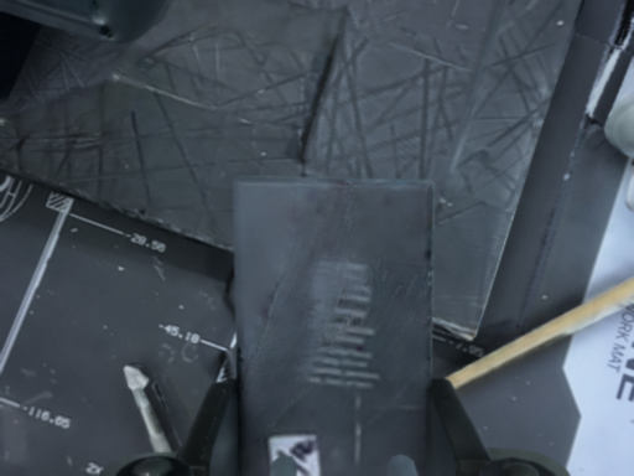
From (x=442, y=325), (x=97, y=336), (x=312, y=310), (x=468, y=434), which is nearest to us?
(x=468, y=434)

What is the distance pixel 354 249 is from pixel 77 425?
0.14m

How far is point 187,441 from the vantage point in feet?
0.34

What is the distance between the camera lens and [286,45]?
205mm

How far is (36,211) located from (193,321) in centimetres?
7.1

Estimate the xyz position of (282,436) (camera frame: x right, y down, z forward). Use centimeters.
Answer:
(-0.7, 4.2, 12.8)

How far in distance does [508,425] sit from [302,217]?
0.14m

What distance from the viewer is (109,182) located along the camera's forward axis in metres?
0.20

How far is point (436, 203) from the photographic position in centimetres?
19.9

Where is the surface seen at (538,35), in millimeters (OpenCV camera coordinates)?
(75, -69, 207)

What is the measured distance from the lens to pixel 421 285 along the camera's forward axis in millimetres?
123

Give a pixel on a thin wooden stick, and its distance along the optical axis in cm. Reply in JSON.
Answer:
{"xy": [556, 332], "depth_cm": 21.3}

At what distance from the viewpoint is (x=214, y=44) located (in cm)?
20.4

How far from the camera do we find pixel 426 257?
0.401 feet

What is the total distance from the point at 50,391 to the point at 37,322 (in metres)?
0.03

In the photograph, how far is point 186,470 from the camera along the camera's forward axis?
0.09 metres

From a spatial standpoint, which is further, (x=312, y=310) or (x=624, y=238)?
(x=624, y=238)
